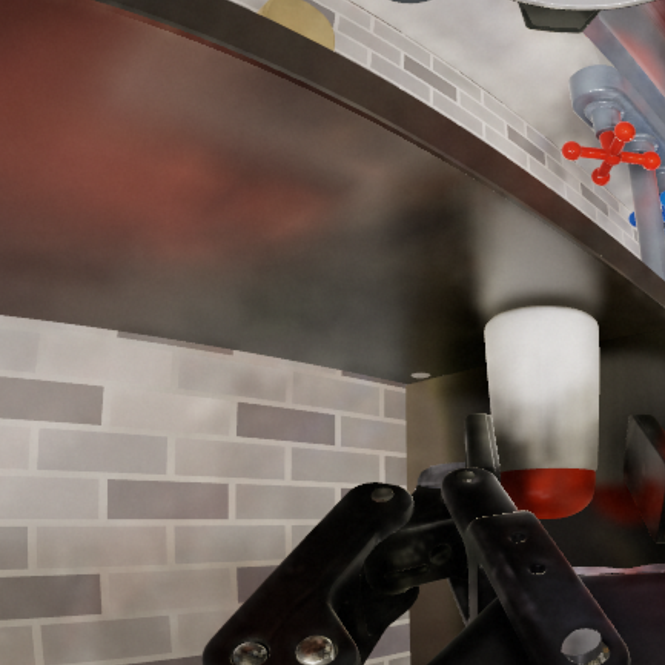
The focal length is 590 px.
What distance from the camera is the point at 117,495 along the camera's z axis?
17.1 centimetres

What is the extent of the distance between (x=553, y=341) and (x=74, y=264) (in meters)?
0.124

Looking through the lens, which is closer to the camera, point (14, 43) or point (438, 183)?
point (14, 43)

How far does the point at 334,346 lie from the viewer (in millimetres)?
205

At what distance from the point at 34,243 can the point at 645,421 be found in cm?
15.9

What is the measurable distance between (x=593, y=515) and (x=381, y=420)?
99 millimetres

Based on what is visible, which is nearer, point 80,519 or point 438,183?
point 438,183

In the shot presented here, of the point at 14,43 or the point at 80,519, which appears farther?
the point at 80,519

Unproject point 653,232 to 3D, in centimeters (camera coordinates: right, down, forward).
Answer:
(18.6, -7.1, 32.1)

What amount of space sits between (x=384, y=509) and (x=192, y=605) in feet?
0.324

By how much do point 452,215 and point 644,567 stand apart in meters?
0.077

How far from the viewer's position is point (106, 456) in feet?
0.565

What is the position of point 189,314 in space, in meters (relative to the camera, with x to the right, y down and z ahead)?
(-0.042, -0.007, 0.173)

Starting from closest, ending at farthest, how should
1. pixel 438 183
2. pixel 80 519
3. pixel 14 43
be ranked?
pixel 14 43 < pixel 438 183 < pixel 80 519

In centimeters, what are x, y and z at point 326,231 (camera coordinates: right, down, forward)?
(-0.2, -2.2, 12.7)

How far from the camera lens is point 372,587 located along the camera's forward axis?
4.69 inches

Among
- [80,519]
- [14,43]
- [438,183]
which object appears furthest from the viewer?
[80,519]

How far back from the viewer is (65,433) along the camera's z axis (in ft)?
0.547

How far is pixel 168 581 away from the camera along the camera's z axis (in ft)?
0.563

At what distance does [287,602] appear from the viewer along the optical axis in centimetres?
8.7

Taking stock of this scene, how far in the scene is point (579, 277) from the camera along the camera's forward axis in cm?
13.9

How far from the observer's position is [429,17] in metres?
0.304

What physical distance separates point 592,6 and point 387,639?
0.920 ft
